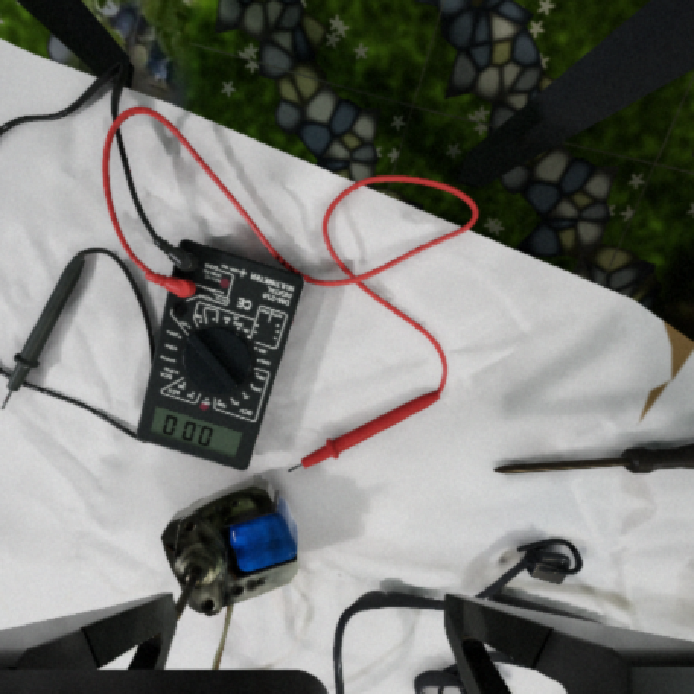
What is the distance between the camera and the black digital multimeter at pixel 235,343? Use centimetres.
approximately 21.2 cm

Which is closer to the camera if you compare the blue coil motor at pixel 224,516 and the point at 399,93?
the blue coil motor at pixel 224,516

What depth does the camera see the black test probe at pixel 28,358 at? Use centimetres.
approximately 21.7 cm

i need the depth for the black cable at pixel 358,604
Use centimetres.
approximately 25.1 cm

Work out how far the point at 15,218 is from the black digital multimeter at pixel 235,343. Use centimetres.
approximately 15.2 cm

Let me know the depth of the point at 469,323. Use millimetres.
approximately 249 mm

